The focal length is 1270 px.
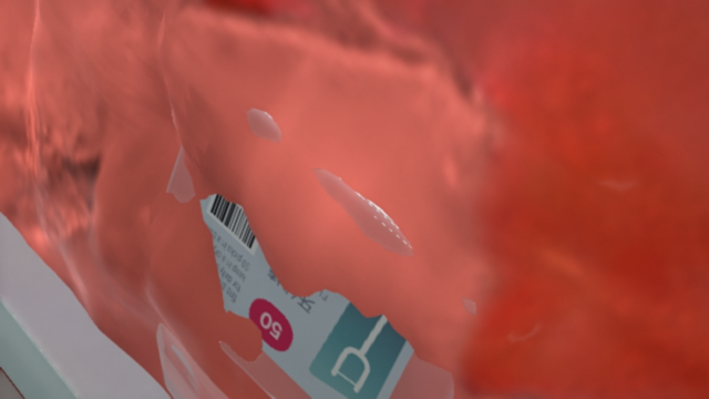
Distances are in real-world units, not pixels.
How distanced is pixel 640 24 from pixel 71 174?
143 mm

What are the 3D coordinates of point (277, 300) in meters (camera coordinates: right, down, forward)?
(-0.016, 0.021, 0.264)

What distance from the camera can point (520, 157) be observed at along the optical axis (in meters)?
0.224

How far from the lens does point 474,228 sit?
23.1 centimetres

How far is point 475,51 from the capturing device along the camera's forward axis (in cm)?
23.2

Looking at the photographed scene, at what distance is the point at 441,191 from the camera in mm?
236

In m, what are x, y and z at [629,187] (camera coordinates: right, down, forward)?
(0.048, -0.002, 0.222)

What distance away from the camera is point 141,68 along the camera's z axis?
274 millimetres

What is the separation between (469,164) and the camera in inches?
9.00

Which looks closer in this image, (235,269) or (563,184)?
(563,184)

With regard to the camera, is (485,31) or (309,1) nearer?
(485,31)

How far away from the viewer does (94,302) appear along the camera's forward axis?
31.4cm

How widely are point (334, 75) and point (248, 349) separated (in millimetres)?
64

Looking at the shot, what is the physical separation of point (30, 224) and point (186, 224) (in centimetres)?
7.2

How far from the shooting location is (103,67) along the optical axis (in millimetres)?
277

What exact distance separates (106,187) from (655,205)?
0.125 m

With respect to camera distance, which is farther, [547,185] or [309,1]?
[309,1]
